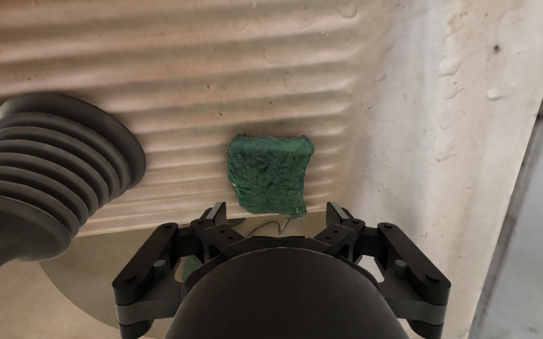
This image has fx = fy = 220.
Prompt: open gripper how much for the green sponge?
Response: About 3.0 in

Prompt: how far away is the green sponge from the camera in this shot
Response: About 8.5 in

